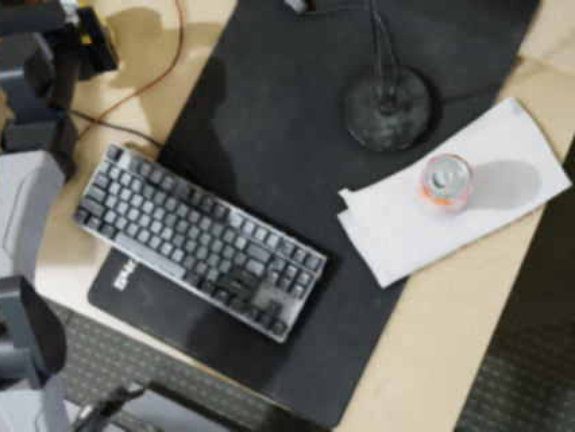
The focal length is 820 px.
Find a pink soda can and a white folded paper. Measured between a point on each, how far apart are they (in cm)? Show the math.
Pink soda can: at (435, 197), depth ≈ 101.0 cm
White folded paper: at (382, 236), depth ≈ 111.9 cm
Gap in the image plane ≈ 7.8 cm
Depth gap = 111.9 - 101.0 = 10.9 cm
Distance = sqrt(gap in the image plane^2 + depth gap^2) = sqrt(7.8^2 + 10.9^2) = 13.4 cm
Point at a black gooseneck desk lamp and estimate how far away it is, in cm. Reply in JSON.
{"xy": [374, 120], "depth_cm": 113.2}
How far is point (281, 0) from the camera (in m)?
1.19
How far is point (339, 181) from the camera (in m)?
1.15
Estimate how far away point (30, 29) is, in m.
1.00
